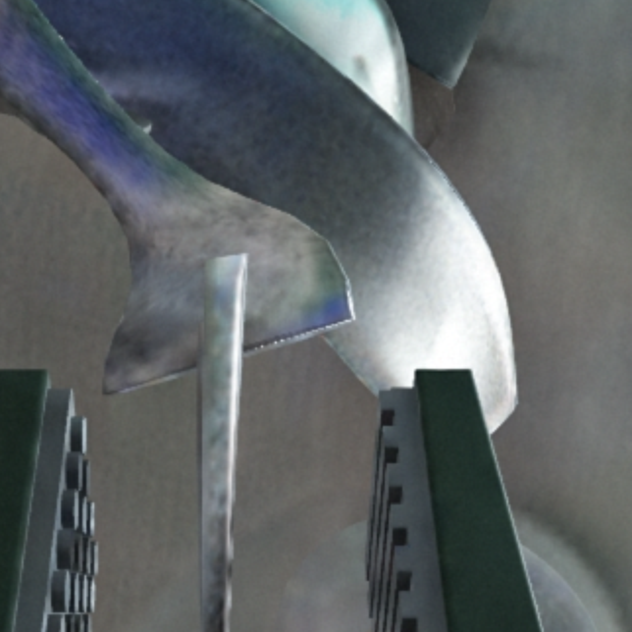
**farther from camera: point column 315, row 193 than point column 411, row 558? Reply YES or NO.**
YES

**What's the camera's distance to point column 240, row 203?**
13.7 cm

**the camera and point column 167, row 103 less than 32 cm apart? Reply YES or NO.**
YES

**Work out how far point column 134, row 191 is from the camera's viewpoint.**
13.7 cm

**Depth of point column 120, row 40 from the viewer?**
17.4 cm

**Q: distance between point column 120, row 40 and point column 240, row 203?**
4.6 cm

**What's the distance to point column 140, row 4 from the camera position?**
17.5 cm

